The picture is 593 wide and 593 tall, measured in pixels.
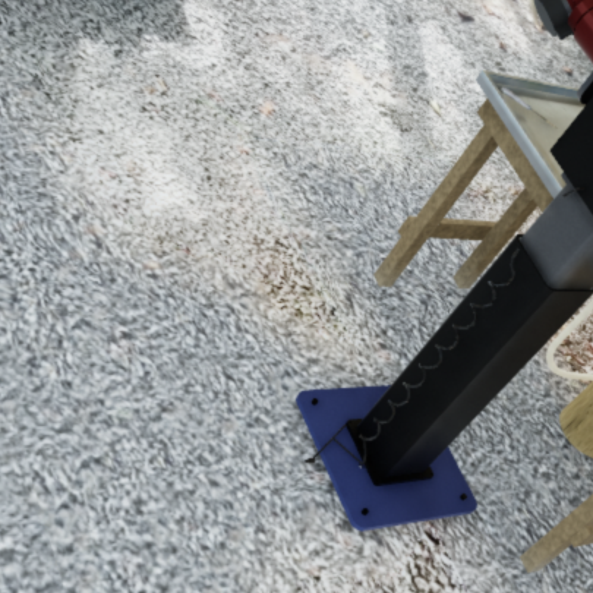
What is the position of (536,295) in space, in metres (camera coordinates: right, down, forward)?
(0.517, -0.004, 2.298)

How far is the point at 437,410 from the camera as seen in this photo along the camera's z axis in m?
2.56

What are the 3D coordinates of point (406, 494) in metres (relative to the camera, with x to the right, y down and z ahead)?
(0.285, 0.513, 2.759)

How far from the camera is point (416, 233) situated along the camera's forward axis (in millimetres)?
3202

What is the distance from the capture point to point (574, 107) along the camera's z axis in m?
3.08

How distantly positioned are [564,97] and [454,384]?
104.9cm

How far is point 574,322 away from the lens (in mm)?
2945

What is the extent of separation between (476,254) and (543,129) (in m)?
0.67

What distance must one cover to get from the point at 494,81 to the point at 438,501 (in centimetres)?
114.2

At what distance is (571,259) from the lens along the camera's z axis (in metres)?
2.23

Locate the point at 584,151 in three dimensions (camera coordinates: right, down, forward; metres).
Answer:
(0.587, -0.295, 2.181)

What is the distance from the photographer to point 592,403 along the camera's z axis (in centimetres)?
320.2

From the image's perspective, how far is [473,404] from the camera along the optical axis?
259.5 centimetres

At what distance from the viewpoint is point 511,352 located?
96.03 inches

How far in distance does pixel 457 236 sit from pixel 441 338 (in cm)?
89.9

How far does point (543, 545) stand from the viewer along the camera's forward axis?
2.77m
